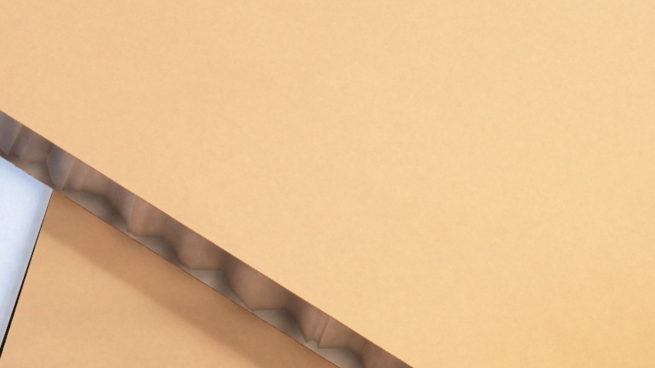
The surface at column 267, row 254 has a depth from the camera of 56.4 cm.
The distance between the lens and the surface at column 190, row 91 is 57.3 cm.
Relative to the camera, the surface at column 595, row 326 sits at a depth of 56.9 cm.
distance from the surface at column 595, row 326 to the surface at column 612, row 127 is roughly 4.0 cm
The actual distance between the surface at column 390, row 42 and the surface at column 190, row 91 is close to 4.0 cm.
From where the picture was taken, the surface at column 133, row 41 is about 57.4 cm away.
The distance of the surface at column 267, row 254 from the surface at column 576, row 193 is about 6.1 cm.
